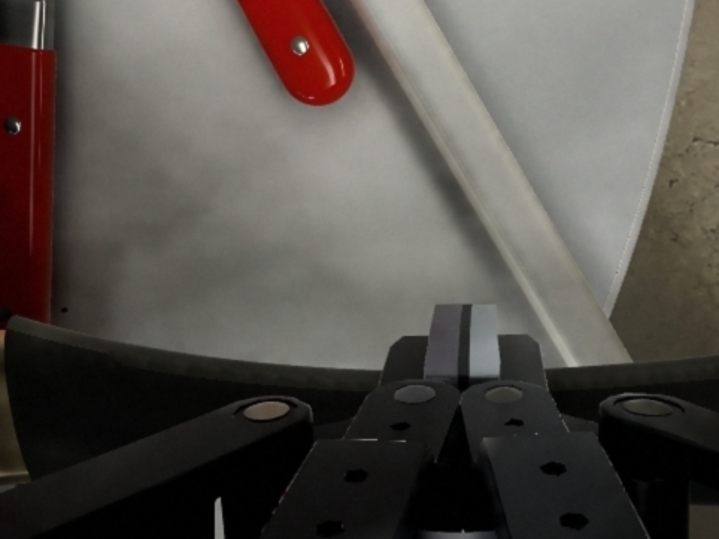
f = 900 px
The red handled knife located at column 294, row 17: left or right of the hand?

left

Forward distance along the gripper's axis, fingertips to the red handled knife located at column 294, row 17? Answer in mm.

roughly 74 millimeters

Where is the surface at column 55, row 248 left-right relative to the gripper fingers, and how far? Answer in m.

0.113 meters left

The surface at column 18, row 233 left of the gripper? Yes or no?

yes

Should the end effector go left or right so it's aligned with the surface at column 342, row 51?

left

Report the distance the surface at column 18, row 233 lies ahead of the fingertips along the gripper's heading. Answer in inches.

roughly 2.9 inches

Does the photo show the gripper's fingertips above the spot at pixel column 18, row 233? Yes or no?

no

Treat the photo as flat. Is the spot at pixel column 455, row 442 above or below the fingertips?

below

